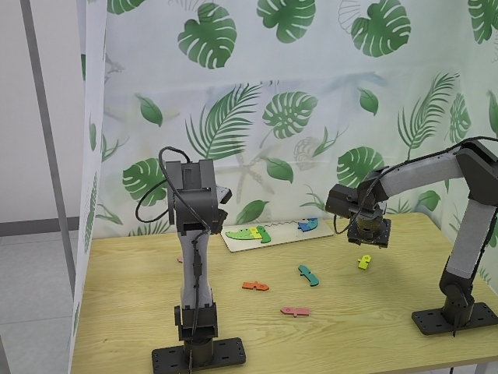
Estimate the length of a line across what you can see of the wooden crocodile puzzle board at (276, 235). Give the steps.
True size ~ 32.9 cm
Edge pixels: (223, 240), (332, 230)
Size in pixels = sqrt((332 - 223)**2 + (240 - 230)**2) = 109 px
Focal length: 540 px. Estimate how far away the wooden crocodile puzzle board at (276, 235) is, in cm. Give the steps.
Depth = focal length * true size / size in pixels = 540 * 32.9 / 109 = 163.0 cm
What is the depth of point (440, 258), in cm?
153.4
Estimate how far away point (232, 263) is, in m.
1.492
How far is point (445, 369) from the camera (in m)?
2.134
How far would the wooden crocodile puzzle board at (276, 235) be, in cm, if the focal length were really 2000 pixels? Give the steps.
Depth = focal length * true size / size in pixels = 2000 * 32.9 / 109 = 603.7 cm
